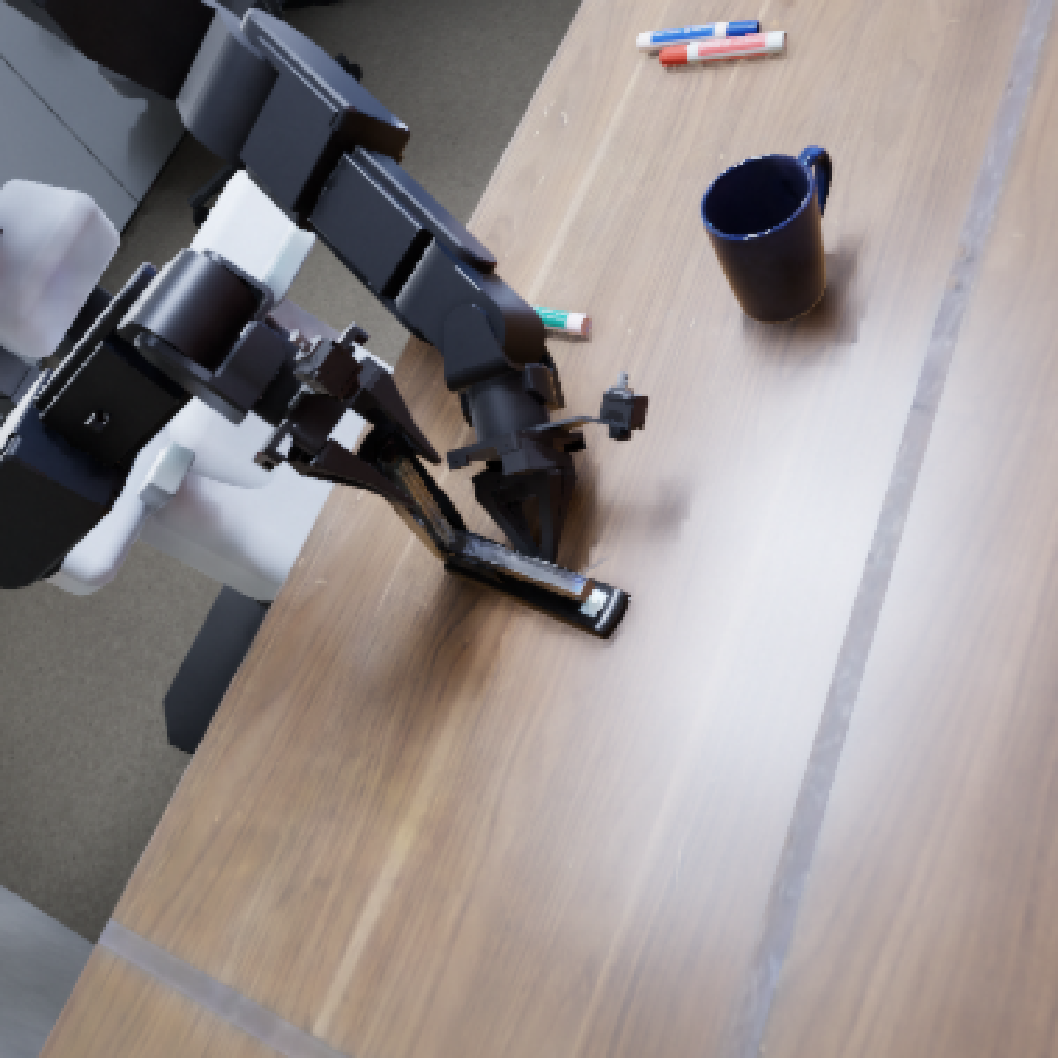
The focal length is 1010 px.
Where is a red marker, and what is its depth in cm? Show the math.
Position in the image: (710, 48)
Opposite edges: (687, 54), (787, 41)
Size in the image = sqrt((787 - 687)^2 + (54 - 41)^2) = 101 px
Physical size: about 9.3 cm
Distance = focal length * physical size / size in the image = 1010 * 9.3 / 101 = 93.0 cm
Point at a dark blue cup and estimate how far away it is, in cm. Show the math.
Position in the image: (788, 269)
Opposite edges: (766, 154), (766, 323)
Size in the image = 323 - 154 = 169 px
Physical size: about 12.1 cm
Distance = focal length * physical size / size in the image = 1010 * 12.1 / 169 = 72.3 cm
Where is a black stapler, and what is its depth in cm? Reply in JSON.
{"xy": [548, 598], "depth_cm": 73.9}
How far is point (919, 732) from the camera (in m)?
0.601
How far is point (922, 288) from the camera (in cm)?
74.4
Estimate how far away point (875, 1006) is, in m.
0.546
